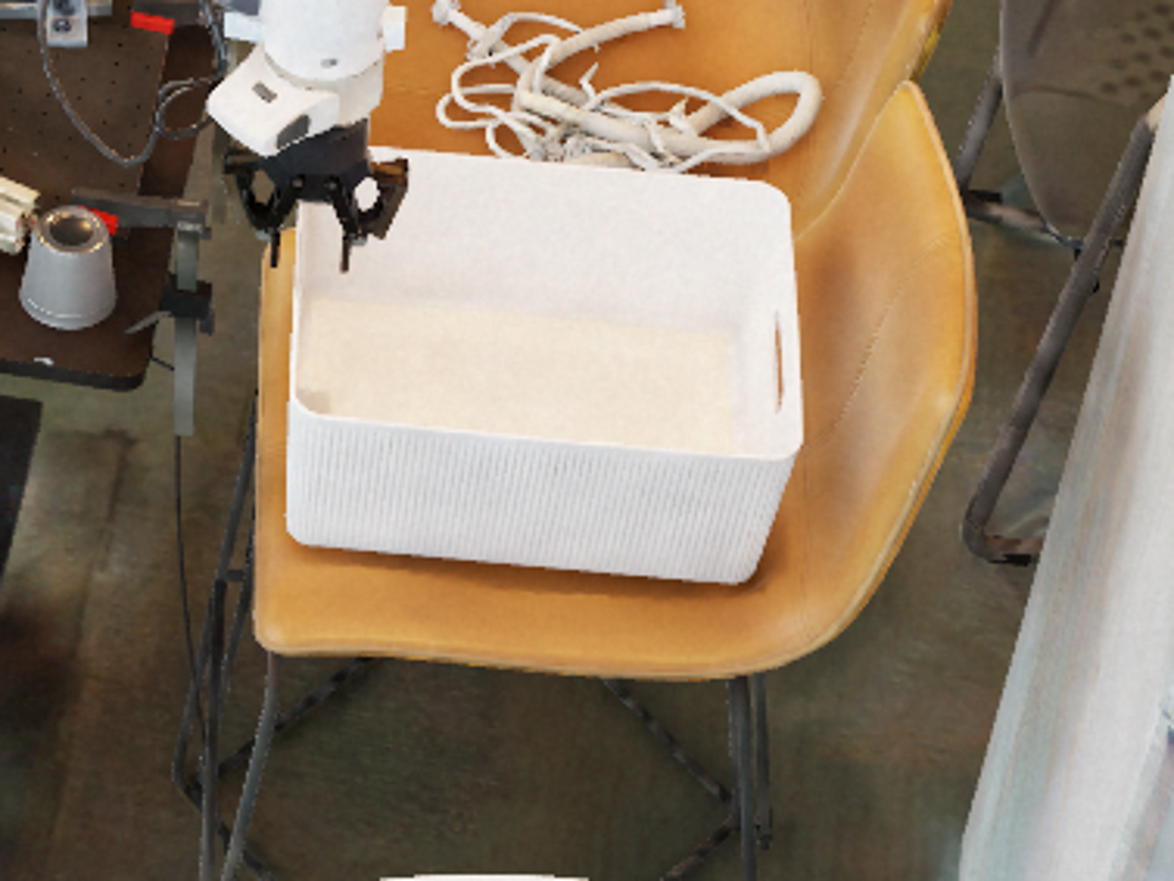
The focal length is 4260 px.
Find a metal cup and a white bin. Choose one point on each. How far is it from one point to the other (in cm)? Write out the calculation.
Metal cup: pixel (70, 294), depth ≈ 337.3 cm
White bin: pixel (571, 356), depth ≈ 340.8 cm
Difference in the image plane ≈ 40.3 cm
Depth difference = 340.8 - 337.3 = 3.5 cm
Total distance = √(difference in the image plane² + depth difference²) = √(40.3² + 3.5²) = 40.5 cm
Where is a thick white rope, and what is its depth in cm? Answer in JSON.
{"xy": [801, 129], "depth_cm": 360.7}
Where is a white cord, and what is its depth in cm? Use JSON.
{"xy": [602, 144], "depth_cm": 358.6}
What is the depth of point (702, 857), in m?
3.948
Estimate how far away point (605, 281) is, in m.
3.415
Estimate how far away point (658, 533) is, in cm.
320.8
